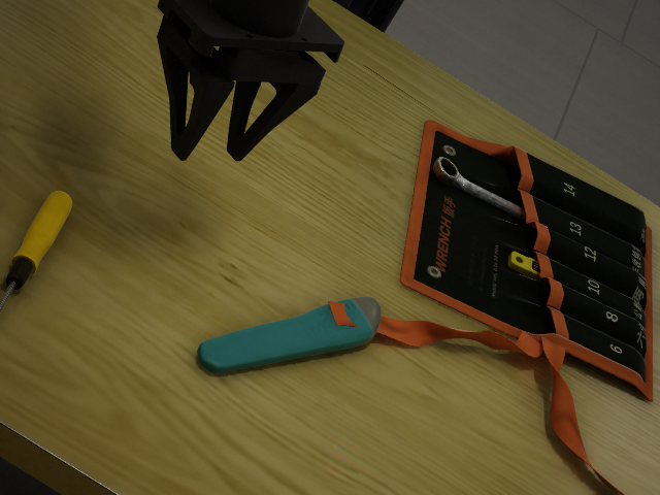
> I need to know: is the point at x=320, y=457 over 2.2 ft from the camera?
yes
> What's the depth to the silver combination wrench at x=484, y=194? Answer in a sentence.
The photo places the silver combination wrench at x=484, y=194 at a depth of 4.7 ft.
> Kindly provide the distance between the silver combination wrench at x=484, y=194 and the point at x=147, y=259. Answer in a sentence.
The actual distance between the silver combination wrench at x=484, y=194 and the point at x=147, y=259 is close to 1.1 ft.
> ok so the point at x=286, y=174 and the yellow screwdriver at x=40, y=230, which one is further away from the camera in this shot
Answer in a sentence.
Between the point at x=286, y=174 and the yellow screwdriver at x=40, y=230, the object deeper in the scene is the point at x=286, y=174.
